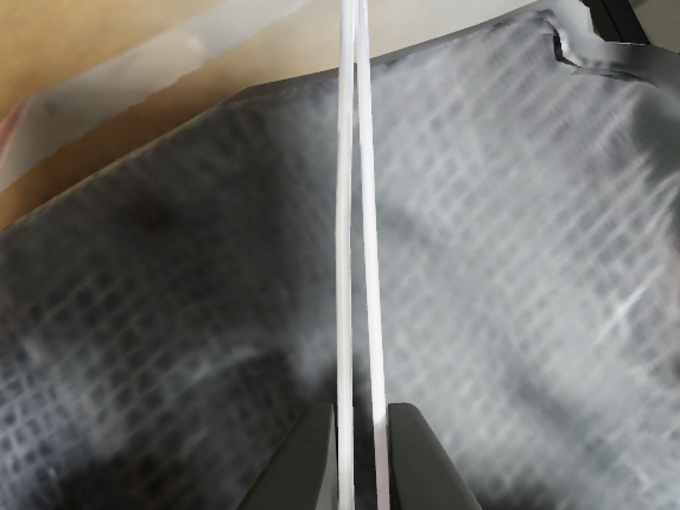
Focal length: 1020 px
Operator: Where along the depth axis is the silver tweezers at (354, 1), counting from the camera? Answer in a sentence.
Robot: From the viewpoint of this photo, the silver tweezers at (354, 1) are 11.6 centimetres away.
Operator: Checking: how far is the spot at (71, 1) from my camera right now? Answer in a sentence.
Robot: The camera sees the spot at (71, 1) at a depth of 19.9 centimetres.
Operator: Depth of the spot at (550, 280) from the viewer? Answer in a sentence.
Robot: The distance from the camera to the spot at (550, 280) is 15.5 centimetres.
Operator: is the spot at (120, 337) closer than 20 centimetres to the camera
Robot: Yes.
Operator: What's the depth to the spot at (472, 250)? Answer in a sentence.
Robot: The spot at (472, 250) lies at roughly 15.4 centimetres from the camera.
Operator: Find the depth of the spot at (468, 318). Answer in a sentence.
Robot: The z-distance from the camera to the spot at (468, 318) is 15.6 centimetres.
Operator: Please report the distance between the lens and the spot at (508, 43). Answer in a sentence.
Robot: The distance from the camera to the spot at (508, 43) comes out to 15.7 centimetres.
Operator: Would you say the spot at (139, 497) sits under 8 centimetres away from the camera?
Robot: No.
